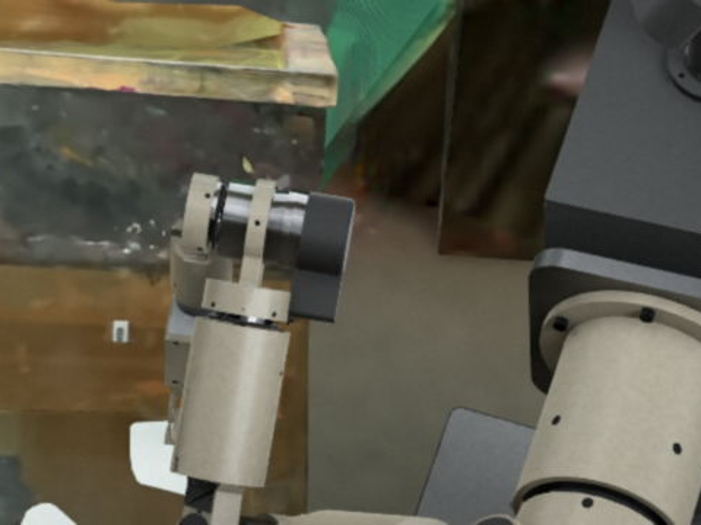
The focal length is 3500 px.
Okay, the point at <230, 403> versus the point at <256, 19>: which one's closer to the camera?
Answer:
The point at <230, 403>
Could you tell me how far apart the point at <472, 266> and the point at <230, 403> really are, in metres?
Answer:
~1.40 m
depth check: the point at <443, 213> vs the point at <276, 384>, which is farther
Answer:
The point at <443, 213>
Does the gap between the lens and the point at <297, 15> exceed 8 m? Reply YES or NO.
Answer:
NO
